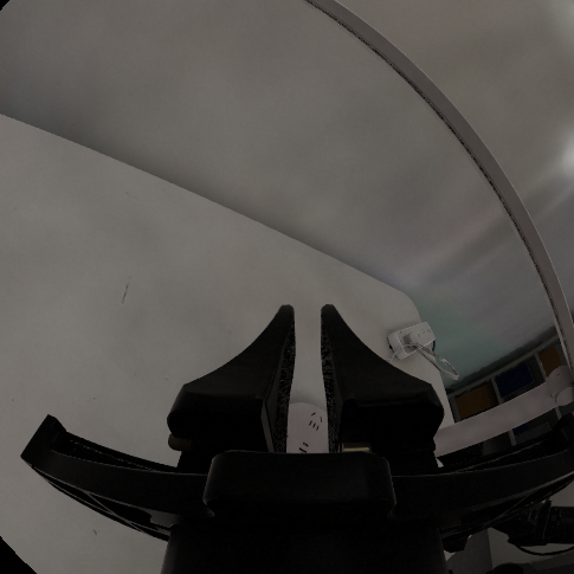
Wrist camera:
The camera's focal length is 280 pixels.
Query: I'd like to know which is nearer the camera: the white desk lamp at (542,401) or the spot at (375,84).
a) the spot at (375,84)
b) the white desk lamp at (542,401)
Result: b
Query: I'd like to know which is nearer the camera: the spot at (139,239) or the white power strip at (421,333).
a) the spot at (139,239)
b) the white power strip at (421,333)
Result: a
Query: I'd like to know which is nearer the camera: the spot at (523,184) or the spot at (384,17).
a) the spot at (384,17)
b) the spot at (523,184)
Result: a
